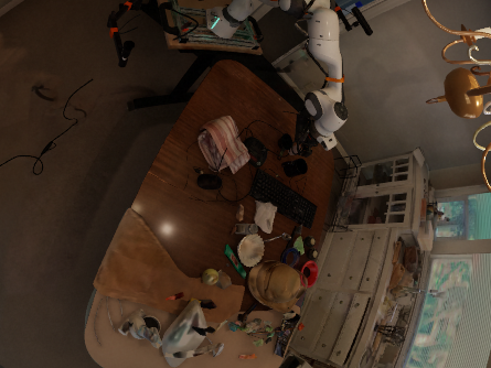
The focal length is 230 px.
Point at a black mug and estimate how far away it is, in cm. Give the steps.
Pixel: (292, 171)
Endpoints: (283, 170), (306, 164)
Apparent size = sqrt((306 - 283)**2 + (170 - 164)**2) = 24 px
Physical size ~ 12.4 cm
Depth = focal length * physical size / apparent size = 230 * 12.4 / 24 = 118.8 cm
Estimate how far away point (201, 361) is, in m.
0.820
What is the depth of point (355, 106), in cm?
233.1
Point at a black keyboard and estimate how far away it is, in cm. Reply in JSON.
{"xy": [294, 206], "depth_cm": 117.7}
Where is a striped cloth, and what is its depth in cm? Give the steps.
Pixel: (225, 127)
Endpoints: (211, 120), (234, 174)
Apparent size = sqrt((234 - 211)**2 + (174 - 120)**2) = 59 px
Physical size ~ 24.4 cm
Depth = focal length * physical size / apparent size = 230 * 24.4 / 59 = 95.1 cm
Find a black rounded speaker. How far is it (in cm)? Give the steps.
Pixel: (249, 143)
Endpoints: (251, 136), (261, 165)
Apparent size = sqrt((261 - 251)**2 + (165 - 136)**2) = 31 px
Physical size ~ 14.0 cm
Depth = focal length * physical size / apparent size = 230 * 14.0 / 31 = 103.9 cm
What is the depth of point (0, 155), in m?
0.904
